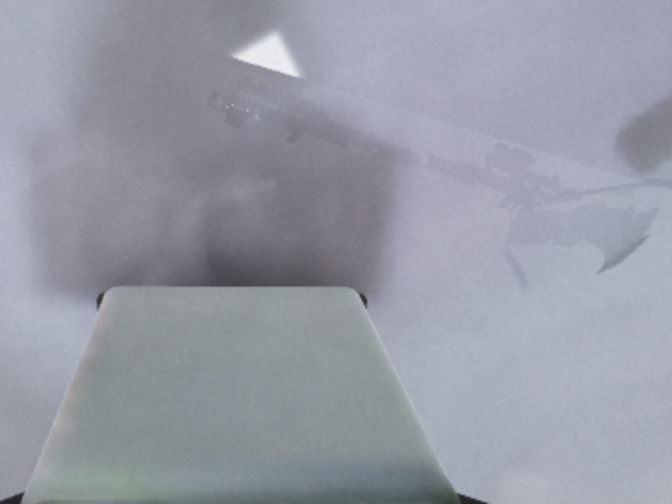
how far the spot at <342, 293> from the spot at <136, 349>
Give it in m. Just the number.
0.069

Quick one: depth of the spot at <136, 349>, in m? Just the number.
0.134

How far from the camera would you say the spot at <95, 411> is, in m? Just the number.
0.113

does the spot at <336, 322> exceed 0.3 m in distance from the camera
No.

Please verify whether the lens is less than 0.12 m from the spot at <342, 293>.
No.

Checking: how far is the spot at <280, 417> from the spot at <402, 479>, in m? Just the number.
0.027

